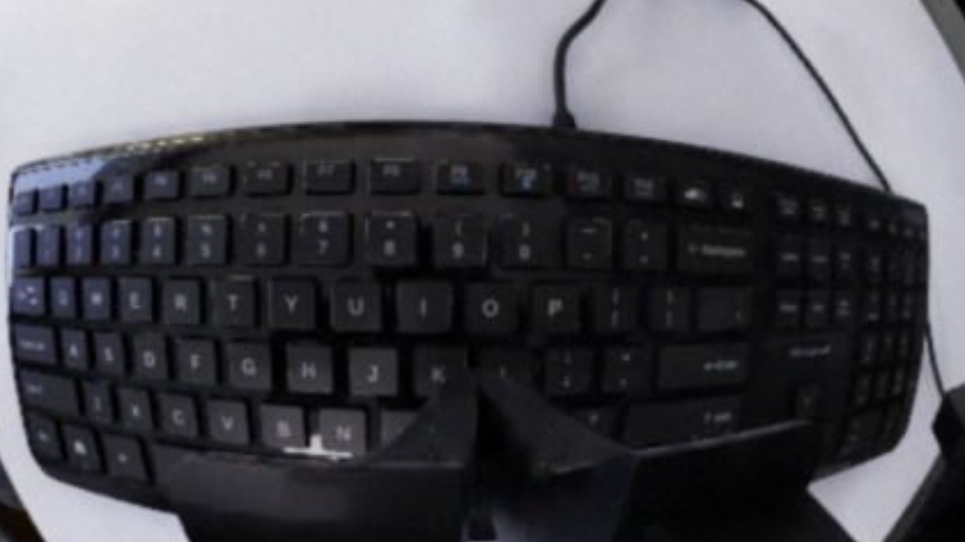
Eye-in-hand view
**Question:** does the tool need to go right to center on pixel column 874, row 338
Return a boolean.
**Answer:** True

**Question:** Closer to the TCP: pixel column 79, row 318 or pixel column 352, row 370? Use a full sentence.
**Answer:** Between pixel column 79, row 318 and pixel column 352, row 370, the end effector is closest to pixel column 352, row 370.

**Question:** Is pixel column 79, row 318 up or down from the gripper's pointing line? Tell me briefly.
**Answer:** Move the gripper up.

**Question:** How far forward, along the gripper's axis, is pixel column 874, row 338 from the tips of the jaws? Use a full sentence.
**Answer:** The remaining forward travel before the fingers are even with pixel column 874, row 338 is 1.3cm.

